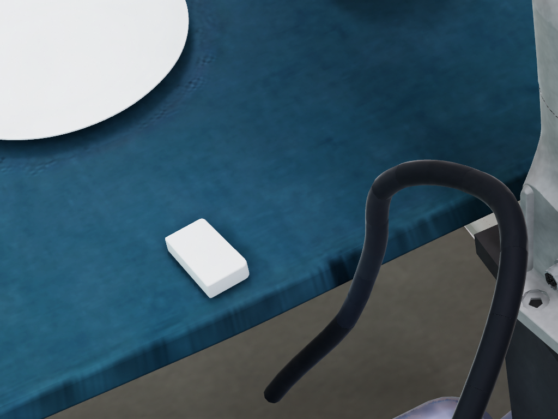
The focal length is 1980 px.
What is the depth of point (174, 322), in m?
1.239
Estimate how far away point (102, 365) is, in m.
1.227
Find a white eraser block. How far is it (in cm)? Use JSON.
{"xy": [212, 263], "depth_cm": 125.3}
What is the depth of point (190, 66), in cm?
141.5
